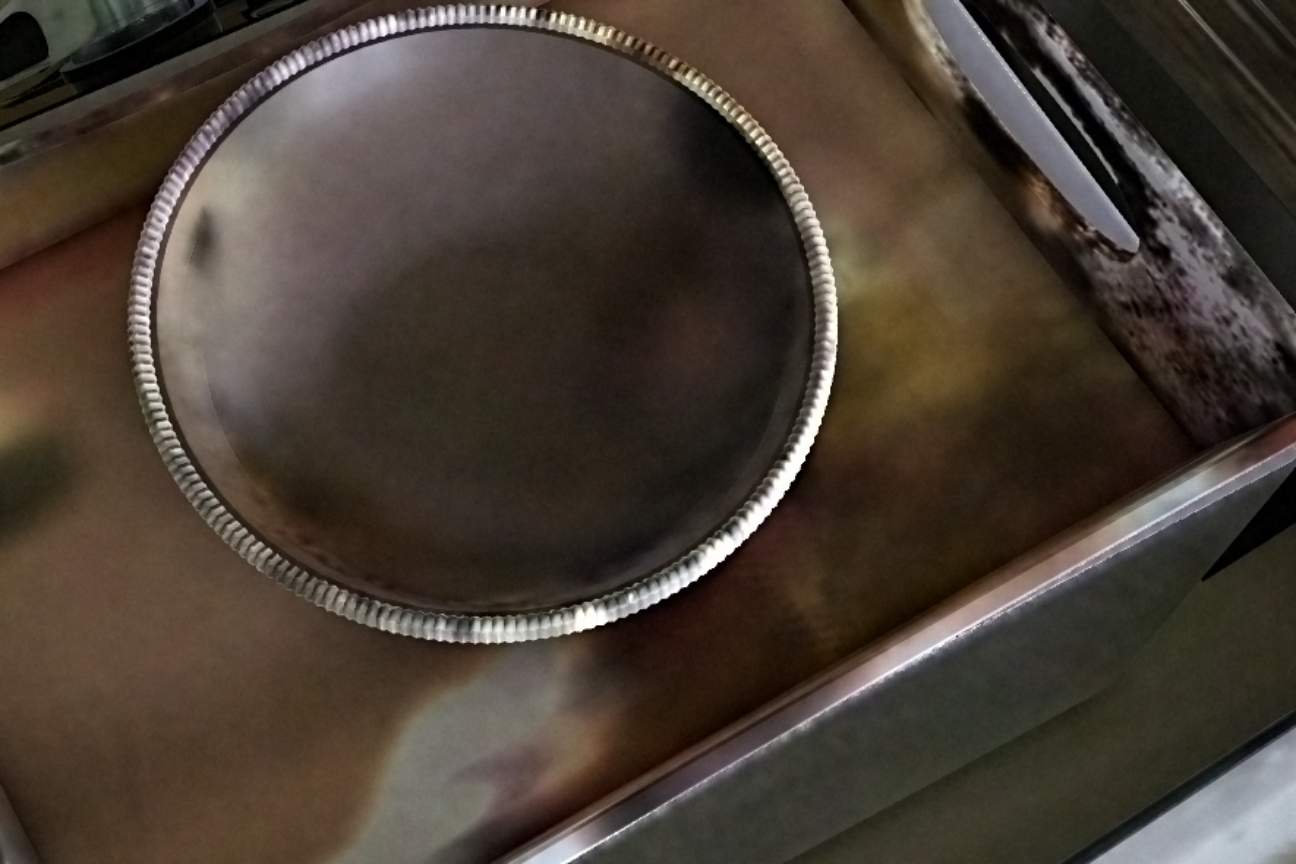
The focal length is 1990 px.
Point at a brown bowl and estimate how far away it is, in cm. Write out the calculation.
Location: (563, 355)
Opposite edges: (127, 323), (837, 323)
Apparent span = 837 − 127 = 710 px
Physical span ≈ 25.1 cm
Distance = focal length × physical span ÷ apparent span = 1990 × 25.1 ÷ 710 = 70.4 cm
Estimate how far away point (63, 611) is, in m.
0.725
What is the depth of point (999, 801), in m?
1.021
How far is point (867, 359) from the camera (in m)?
0.767
